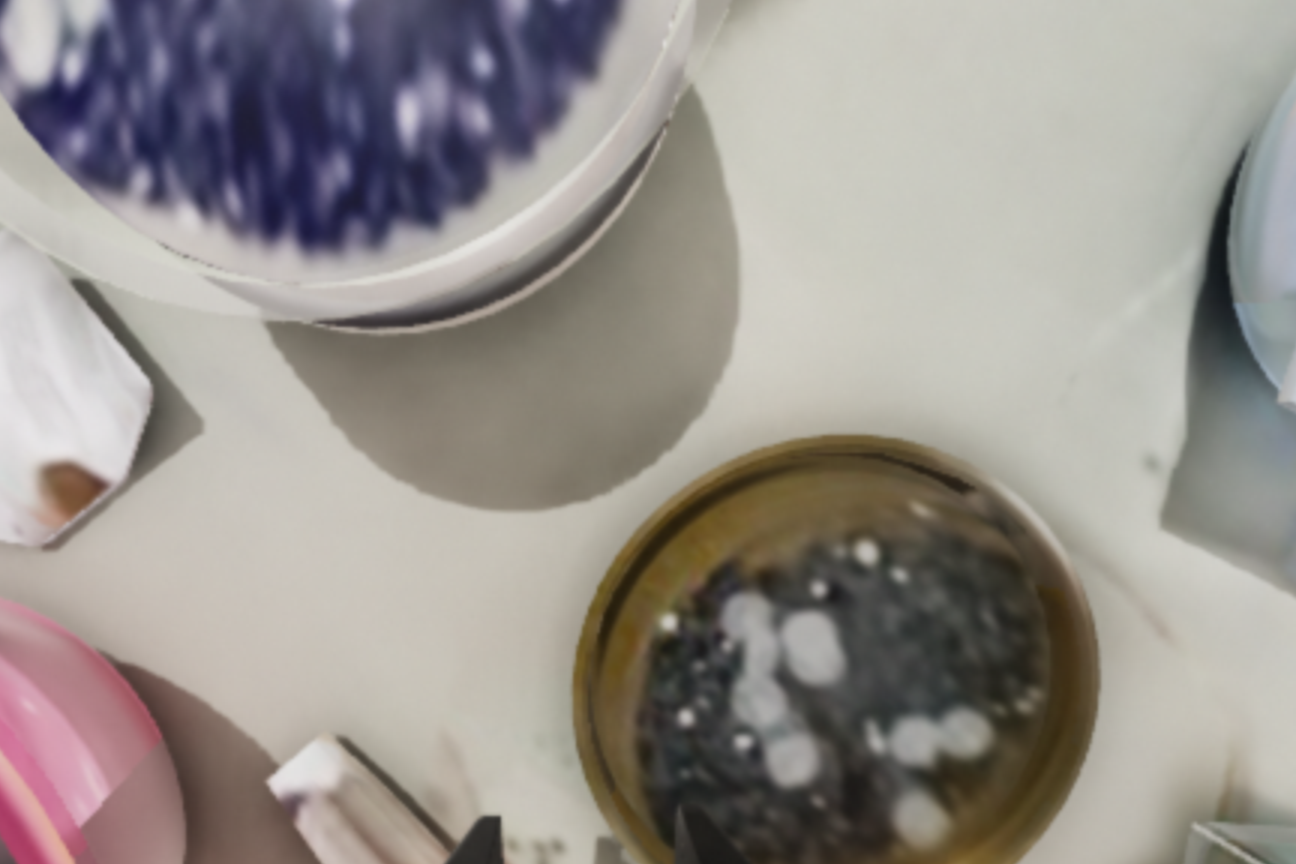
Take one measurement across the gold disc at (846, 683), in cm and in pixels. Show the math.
Physical size ≈ 10.7 cm
Edges: (589, 606), (1085, 755)
Size in the image = √((1085 − 589)² + (755 − 606)²) = 518 px
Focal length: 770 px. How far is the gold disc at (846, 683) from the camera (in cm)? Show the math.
Distance = focal length × physical size ÷ size in the image = 770 × 10.7 ÷ 518 = 15.9 cm
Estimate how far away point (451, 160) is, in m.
0.095
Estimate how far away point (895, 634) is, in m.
0.162
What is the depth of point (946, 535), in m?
0.160
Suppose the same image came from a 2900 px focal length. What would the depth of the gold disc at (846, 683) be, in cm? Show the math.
Distance = focal length × physical size ÷ size in the image = 2900 × 10.7 ÷ 518 = 59.9 cm
